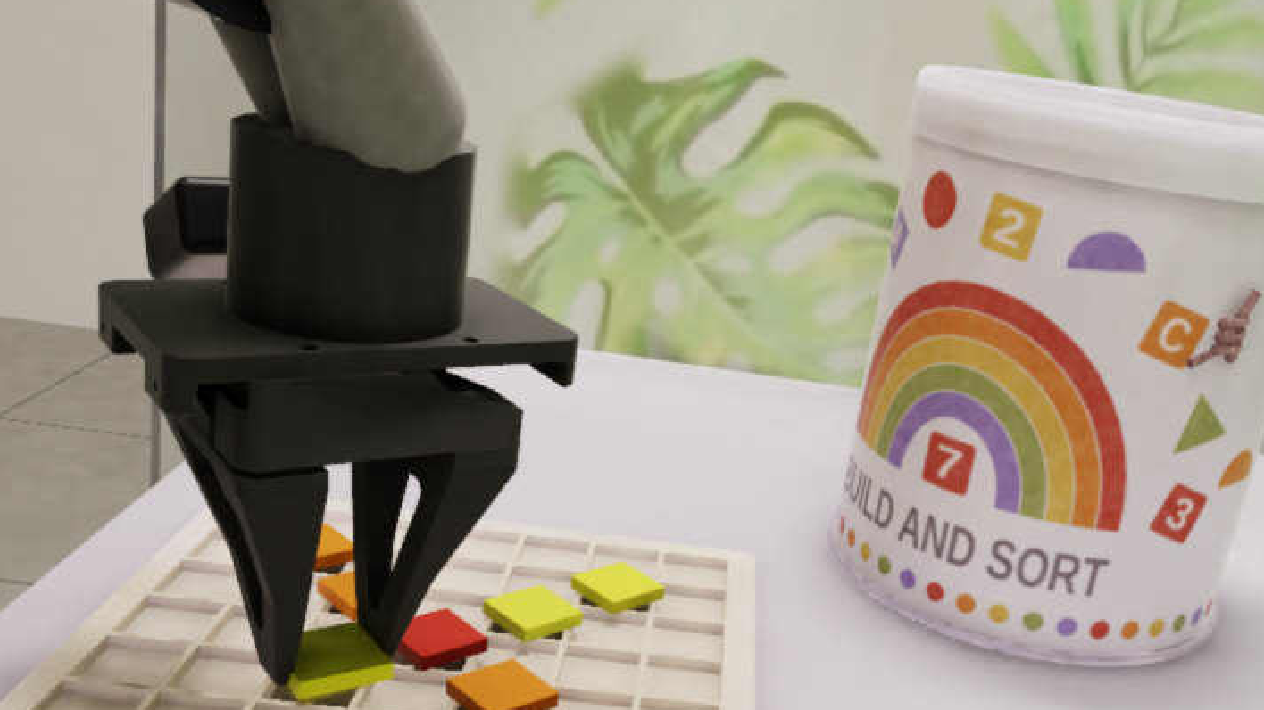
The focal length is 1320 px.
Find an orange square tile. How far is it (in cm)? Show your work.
Location: (498, 705)
Edge pixels: (462, 706), (542, 680)
Size in the image = sqrt((542 - 462)**2 + (706 - 680)**2) = 84 px
True size ~ 2.7 cm
Distance from the camera = focal length * true size / size in the image = 1320 * 2.7 / 84 = 42.4 cm
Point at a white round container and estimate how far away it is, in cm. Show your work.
Location: (1139, 409)
Edge pixels: (1017, 656), (1117, 183)
Size in the image = sqrt((1117 - 1017)**2 + (656 - 183)**2) = 483 px
True size ~ 18.9 cm
Distance from the camera = focal length * true size / size in the image = 1320 * 18.9 / 483 = 51.7 cm
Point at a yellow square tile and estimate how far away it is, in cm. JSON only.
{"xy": [541, 607], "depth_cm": 47.7}
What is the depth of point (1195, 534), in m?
0.523
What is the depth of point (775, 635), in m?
0.510
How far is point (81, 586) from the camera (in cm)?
46.6
